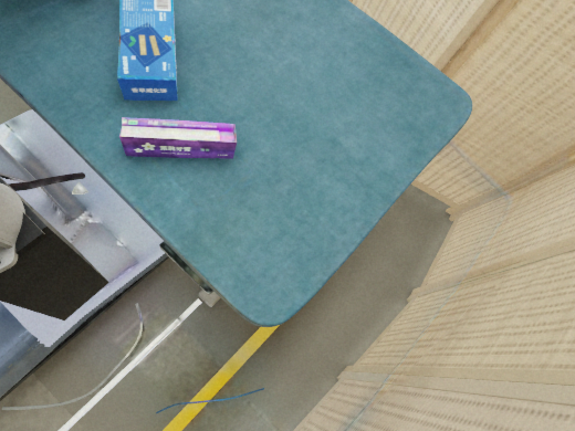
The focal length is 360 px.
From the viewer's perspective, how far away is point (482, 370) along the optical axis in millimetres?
726

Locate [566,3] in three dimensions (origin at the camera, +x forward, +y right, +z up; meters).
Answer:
(0.945, 0.661, 0.501)

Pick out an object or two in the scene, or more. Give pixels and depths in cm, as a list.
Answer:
- purple box [147,133]: 58.1 cm
- blue cookie box [135,80]: 61.8 cm

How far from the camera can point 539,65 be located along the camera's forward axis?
1.076 m

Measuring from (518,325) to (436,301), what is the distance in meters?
0.475

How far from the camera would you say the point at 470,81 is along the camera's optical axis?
46.95 inches

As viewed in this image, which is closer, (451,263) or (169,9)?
(169,9)

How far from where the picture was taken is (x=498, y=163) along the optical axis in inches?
54.66

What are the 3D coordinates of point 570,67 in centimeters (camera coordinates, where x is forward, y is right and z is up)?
(105.0, 74.8, 38.9)

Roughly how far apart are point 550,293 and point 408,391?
1.220ft

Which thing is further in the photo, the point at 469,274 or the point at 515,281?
the point at 469,274

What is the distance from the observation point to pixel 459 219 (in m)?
1.616

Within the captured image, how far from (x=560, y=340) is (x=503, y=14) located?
82.5cm

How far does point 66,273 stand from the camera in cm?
70.6

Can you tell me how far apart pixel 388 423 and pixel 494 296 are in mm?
427

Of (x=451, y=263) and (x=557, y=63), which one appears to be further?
(x=451, y=263)

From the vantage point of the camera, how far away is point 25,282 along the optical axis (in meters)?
0.606

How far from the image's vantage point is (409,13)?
1.231 m
